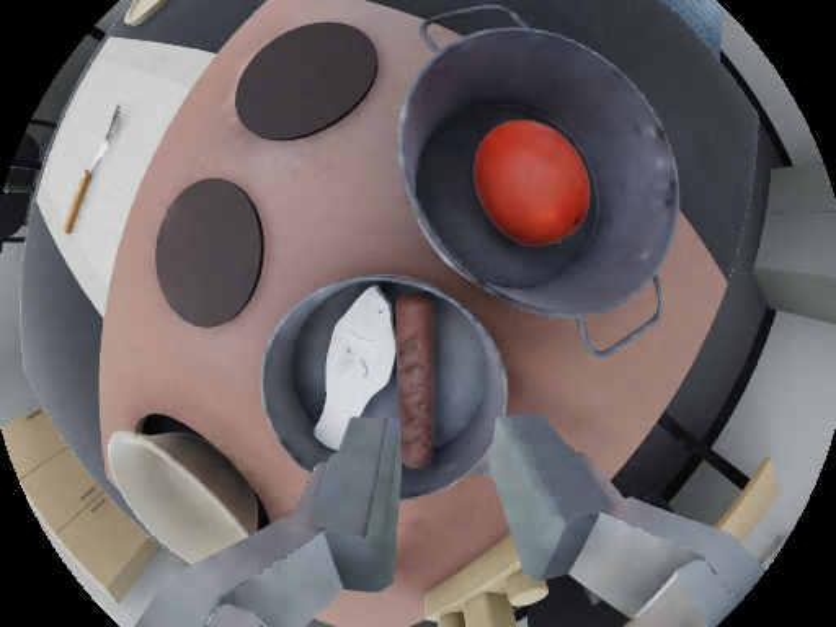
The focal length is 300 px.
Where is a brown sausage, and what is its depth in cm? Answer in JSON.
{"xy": [410, 355], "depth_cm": 14.3}
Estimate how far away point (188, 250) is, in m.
0.155
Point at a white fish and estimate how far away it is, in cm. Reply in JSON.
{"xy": [371, 329], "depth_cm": 14.8}
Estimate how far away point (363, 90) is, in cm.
13.9
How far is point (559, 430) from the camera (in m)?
0.179
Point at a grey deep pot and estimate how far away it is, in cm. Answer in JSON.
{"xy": [611, 133], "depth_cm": 11.1}
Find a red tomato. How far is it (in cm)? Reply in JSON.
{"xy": [513, 190], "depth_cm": 10.8}
